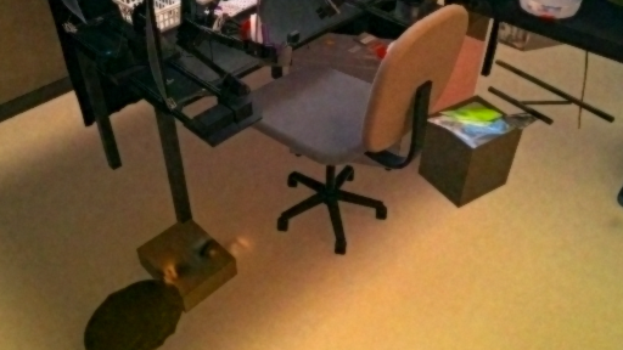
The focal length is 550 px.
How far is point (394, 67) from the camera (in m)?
1.523
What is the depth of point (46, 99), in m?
3.196
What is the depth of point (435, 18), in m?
1.564
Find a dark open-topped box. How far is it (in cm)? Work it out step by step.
Position in the image: (438, 154)
Endpoints: (420, 162), (509, 169)
Size in the image = √((509 − 420)² + (169 − 162)²) = 89 px
Physical size ≈ 39.7 cm
Distance from the camera = focal length × physical size / size in the image = 550 × 39.7 / 89 = 245.3 cm
